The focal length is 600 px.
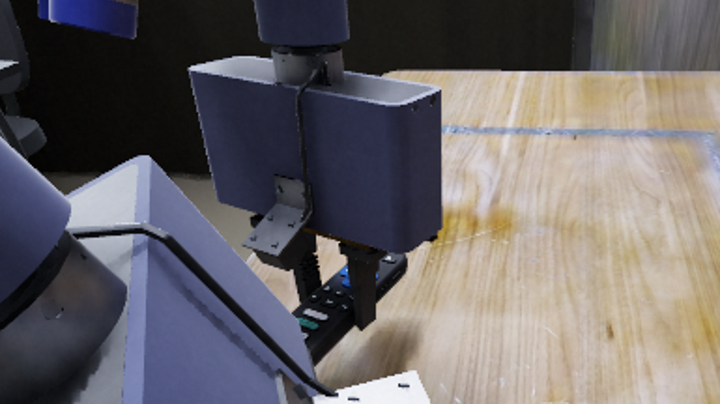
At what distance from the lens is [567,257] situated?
52.0 cm

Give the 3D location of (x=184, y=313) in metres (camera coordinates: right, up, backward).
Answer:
(-0.040, -0.027, -0.152)

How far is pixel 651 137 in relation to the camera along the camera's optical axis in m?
0.693

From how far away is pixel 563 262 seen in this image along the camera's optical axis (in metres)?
0.514

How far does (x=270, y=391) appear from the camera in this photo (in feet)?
0.555

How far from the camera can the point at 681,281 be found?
18.28 inches

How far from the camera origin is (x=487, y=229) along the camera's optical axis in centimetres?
57.9

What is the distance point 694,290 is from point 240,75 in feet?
1.229

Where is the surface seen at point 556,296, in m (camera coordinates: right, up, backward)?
(0.164, -0.078, -0.477)

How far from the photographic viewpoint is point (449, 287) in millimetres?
512

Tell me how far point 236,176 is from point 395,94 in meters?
0.124

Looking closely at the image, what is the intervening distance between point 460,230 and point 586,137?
0.247m

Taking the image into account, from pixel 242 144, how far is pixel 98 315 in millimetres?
254

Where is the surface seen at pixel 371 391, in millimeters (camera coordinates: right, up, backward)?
(4, -60, -189)

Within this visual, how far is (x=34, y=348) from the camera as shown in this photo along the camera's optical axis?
4.94 inches

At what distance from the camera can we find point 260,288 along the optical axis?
22.3 centimetres

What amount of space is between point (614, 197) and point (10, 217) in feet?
1.876

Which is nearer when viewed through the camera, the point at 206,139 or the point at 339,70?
the point at 339,70

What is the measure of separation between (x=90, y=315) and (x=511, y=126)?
2.288 feet
